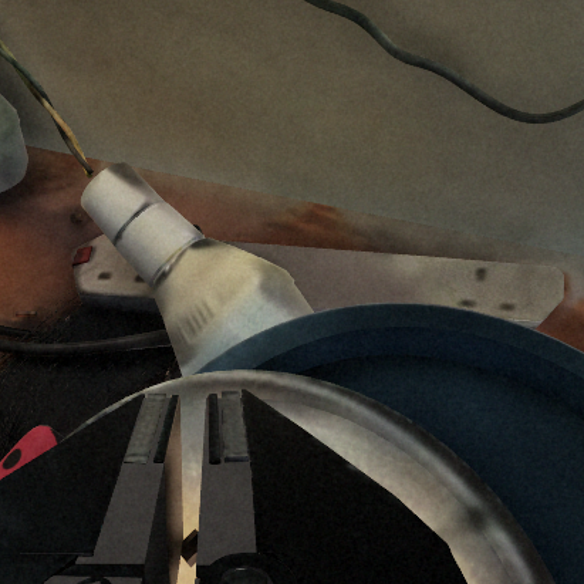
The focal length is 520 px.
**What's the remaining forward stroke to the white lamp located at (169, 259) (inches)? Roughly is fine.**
6 inches along the approach axis.

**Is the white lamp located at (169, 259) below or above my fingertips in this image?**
In the image, the white lamp located at (169, 259) is above the fingertips.

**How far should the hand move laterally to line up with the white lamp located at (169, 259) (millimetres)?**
18 millimetres to the left, more or less.

